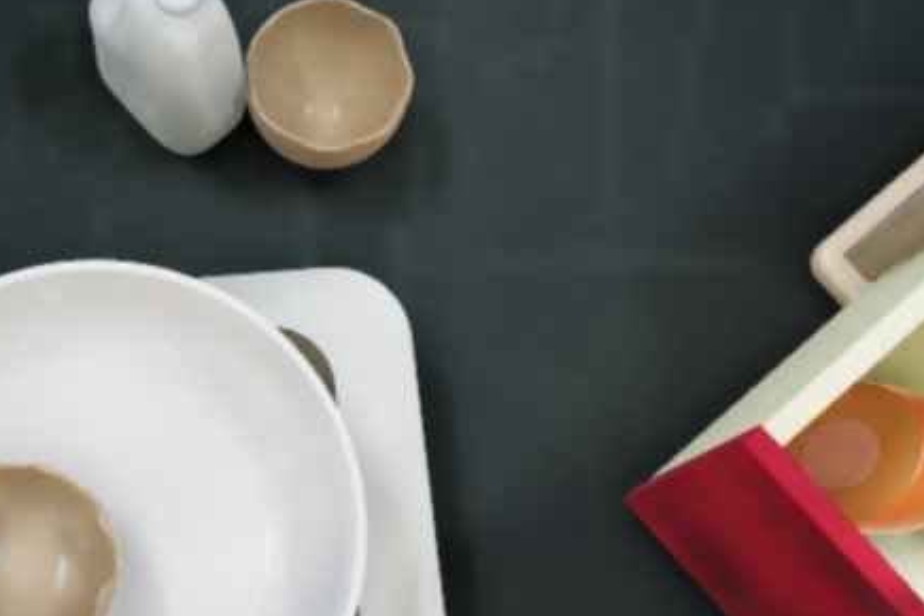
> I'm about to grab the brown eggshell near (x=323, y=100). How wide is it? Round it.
~4 cm
